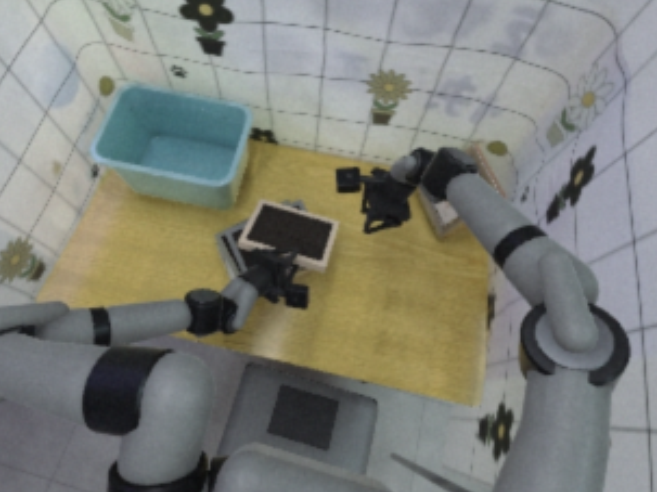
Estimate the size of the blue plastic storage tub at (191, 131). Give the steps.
Physical span ≈ 32.3 cm
Edges: (98, 130), (246, 159)
Span in pixels = √((246 − 98)² + (159 − 130)²) = 151 px
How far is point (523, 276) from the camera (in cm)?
45.4
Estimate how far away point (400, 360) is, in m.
0.93
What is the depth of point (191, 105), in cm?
97.6
